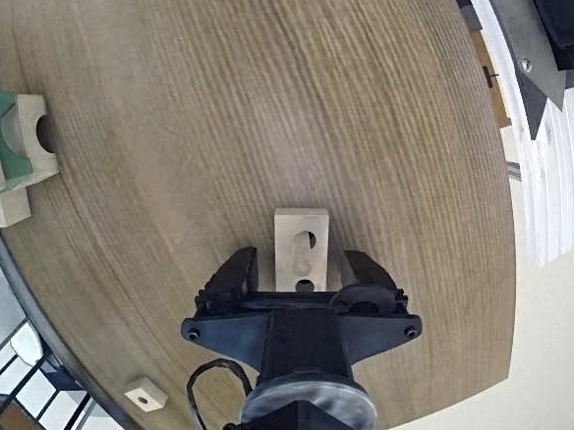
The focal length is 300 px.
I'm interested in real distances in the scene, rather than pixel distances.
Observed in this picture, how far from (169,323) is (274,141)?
152mm

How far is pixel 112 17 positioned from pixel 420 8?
19.2 centimetres

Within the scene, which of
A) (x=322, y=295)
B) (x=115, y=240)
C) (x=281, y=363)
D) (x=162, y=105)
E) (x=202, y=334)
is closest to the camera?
(x=281, y=363)

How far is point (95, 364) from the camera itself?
0.732 ft

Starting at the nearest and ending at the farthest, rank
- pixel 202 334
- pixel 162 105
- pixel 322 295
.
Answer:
pixel 202 334
pixel 322 295
pixel 162 105

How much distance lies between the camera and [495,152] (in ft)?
0.511

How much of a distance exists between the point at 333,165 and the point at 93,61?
0.561 ft

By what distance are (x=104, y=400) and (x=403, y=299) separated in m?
0.337

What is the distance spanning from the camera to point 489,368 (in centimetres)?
21.0

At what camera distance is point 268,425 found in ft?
0.196

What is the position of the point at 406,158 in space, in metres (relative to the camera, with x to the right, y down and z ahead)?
(0.069, -0.033, 0.161)

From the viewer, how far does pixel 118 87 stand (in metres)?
0.153

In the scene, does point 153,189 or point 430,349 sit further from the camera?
point 430,349

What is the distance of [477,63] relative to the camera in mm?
140

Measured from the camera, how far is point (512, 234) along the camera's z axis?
0.561 feet

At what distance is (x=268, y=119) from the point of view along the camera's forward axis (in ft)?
0.517

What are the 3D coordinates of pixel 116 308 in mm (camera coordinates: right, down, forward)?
(-136, 73, 200)

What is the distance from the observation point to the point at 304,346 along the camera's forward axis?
90mm

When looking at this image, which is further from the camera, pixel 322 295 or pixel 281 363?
pixel 322 295

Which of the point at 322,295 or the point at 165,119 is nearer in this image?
the point at 322,295

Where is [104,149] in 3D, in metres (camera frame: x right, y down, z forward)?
(-0.119, -0.043, 0.164)

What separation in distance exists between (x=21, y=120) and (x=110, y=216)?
0.313ft

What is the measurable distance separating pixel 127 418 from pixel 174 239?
263 millimetres
